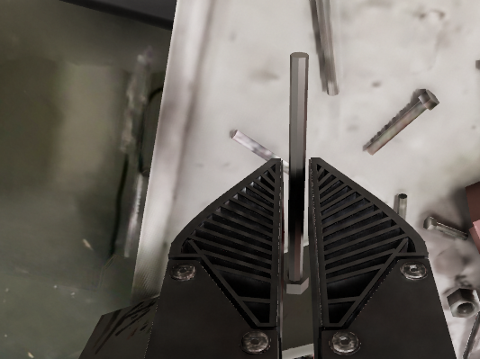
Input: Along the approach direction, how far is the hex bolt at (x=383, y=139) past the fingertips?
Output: 7.6 cm
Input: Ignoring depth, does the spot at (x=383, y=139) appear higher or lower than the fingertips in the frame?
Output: higher
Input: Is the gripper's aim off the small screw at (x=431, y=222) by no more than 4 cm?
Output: no
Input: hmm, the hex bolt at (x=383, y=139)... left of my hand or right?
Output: right
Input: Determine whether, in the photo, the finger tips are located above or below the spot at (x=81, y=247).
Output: above
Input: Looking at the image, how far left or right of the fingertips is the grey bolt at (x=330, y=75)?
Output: right: 1.4 cm
